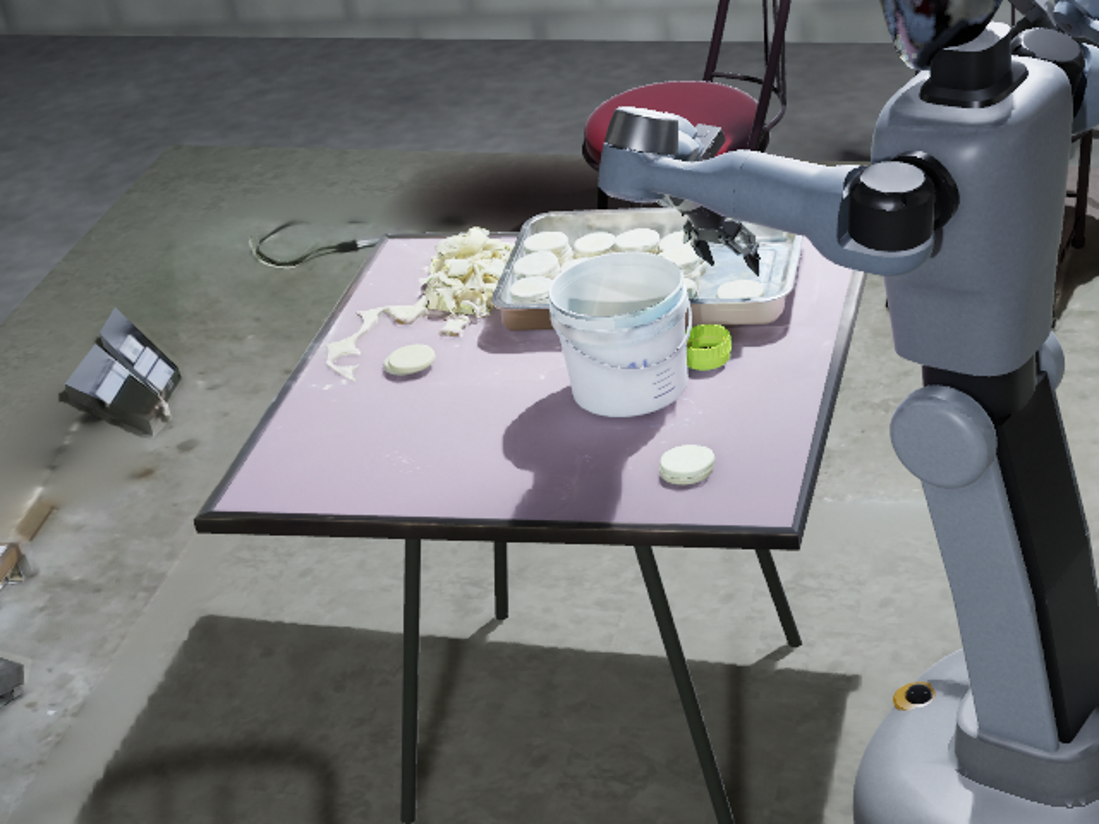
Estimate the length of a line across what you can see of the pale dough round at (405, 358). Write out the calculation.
Physical size ≈ 7.8 cm
Opposite edges: (388, 358), (435, 358)
Size in the image = 435 − 388 = 47 px
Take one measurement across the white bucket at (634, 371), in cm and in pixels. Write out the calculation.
Physical size ≈ 25.5 cm
Opposite edges: (607, 254), (643, 413)
Size in the image = √((643 − 607)² + (413 − 254)²) = 163 px
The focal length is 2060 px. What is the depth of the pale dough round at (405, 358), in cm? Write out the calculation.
Distance from the camera = focal length × physical size / size in the image = 2060 × 7.8 / 47 = 341.9 cm
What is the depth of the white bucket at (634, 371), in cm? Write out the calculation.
Distance from the camera = focal length × physical size / size in the image = 2060 × 25.5 / 163 = 322.3 cm
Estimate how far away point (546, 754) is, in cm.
353.1
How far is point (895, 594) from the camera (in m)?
3.798
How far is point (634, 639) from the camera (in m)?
3.768
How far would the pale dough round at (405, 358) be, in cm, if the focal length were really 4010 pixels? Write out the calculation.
Distance from the camera = focal length × physical size / size in the image = 4010 × 7.8 / 47 = 665.5 cm
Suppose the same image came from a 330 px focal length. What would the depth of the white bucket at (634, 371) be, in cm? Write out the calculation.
Distance from the camera = focal length × physical size / size in the image = 330 × 25.5 / 163 = 51.6 cm
